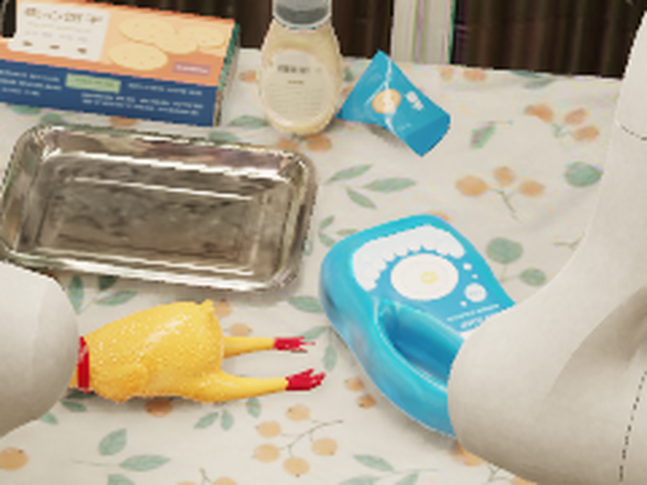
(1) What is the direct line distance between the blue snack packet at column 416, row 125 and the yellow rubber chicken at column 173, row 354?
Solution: around 0.39 meters
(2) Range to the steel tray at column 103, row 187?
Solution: around 3.12 meters
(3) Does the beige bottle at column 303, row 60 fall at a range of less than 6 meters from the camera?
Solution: yes
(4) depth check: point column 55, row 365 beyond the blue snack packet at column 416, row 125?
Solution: no
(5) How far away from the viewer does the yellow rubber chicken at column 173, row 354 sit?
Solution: around 2.89 meters
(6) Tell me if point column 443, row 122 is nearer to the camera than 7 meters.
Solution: yes
